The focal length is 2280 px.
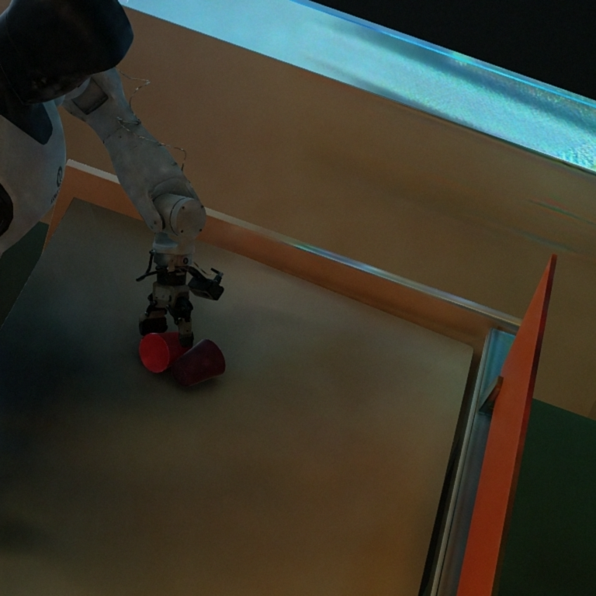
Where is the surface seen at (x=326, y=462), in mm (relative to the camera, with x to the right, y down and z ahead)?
(54, 314, 4350)

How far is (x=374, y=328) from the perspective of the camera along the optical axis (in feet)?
15.513

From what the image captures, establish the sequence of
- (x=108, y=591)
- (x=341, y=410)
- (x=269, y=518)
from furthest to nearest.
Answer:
(x=341, y=410), (x=269, y=518), (x=108, y=591)

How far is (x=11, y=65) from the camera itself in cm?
375.4

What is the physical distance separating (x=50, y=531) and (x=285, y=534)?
0.443 meters

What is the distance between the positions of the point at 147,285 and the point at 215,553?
752 mm

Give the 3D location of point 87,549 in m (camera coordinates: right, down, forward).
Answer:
(-0.368, 0.440, 3.987)

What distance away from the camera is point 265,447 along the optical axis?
4335 millimetres

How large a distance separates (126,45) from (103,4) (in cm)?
8.4

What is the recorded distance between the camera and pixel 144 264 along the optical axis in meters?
4.681

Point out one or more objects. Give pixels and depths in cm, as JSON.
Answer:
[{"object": "purple plastic cup", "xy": [197, 362], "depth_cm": 438.3}]

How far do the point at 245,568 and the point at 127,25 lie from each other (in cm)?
99.5

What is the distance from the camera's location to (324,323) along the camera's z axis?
15.404 ft

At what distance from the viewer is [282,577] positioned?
4.069m

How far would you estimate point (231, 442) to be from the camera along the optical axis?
4319 millimetres

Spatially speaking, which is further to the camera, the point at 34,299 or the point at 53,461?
the point at 34,299

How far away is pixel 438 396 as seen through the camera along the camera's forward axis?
4610mm

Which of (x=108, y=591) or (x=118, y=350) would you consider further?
(x=118, y=350)
